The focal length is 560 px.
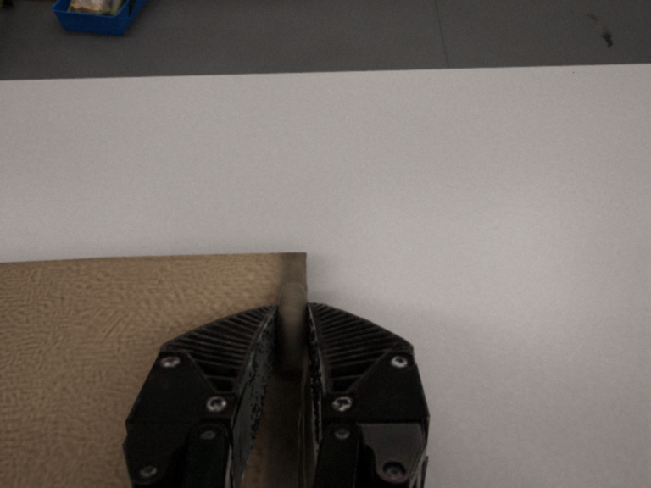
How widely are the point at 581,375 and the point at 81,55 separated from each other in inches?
69.86

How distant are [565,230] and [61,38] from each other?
183.6 cm

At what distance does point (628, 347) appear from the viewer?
221mm

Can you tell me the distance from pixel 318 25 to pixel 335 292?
5.434ft

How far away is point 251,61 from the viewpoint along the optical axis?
5.362ft

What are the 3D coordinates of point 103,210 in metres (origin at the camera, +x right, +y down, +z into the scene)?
(-0.104, -0.016, 0.264)

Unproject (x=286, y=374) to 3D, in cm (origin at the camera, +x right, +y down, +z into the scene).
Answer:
(-1.3, 4.6, 19.5)

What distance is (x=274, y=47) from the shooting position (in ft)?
5.488

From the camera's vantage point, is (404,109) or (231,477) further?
(404,109)

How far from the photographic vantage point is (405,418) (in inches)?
5.16

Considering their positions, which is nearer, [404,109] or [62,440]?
[62,440]

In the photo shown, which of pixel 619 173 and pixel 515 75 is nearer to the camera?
pixel 619 173

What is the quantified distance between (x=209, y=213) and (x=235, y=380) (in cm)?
13.1

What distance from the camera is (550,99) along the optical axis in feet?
1.011

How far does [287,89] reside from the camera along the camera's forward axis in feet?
1.033

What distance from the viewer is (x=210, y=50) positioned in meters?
1.670

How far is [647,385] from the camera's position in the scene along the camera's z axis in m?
0.211
